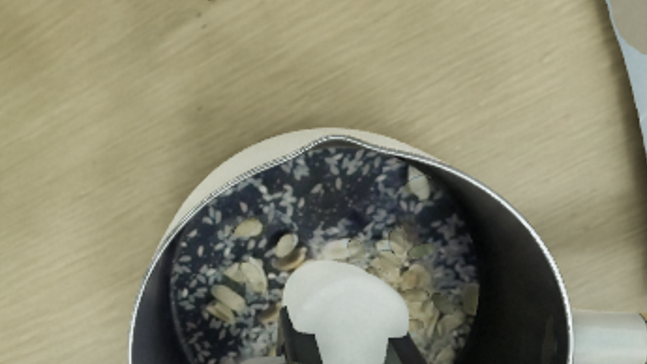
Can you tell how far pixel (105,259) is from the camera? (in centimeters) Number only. 28.4
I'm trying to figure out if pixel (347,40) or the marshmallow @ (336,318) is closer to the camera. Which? marshmallow @ (336,318)
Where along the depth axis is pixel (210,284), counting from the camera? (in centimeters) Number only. 28.7
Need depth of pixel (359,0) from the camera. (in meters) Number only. 0.277
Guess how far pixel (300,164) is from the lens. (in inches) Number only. 11.1
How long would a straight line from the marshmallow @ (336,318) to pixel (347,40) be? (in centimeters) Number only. 16.4
